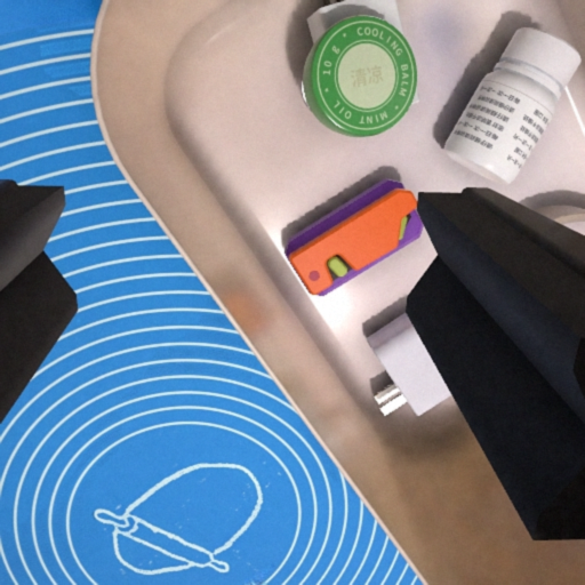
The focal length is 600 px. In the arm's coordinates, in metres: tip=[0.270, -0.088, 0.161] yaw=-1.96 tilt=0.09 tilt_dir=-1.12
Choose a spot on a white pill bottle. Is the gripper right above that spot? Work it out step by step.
White pill bottle: at (489, 130)
Spot straight below the gripper: (227, 149)
Offset right in the picture: about 0.114 m
Offset up in the picture: about 0.012 m
Picture right, in the arm's axes = (cos(yaw), sin(yaw)) = (cos(-1.96), sin(-1.96)) = (-0.379, -0.925)
Picture up, in the arm's axes = (-sin(yaw), cos(yaw)) = (0.925, -0.379)
Move = offset right * picture right + offset up * picture up = 0.114 * (-0.379, -0.925) + 0.012 * (0.925, -0.379) = (-0.032, -0.110) m
New position = tip + move = (0.270, -0.088) + (-0.032, -0.110) = (0.238, -0.198) m
Distance to move = sqrt((-0.032)^2 + (-0.110)^2) = 0.115 m
Lined up (within 0.02 m)? 0.115 >= 0.02, so no
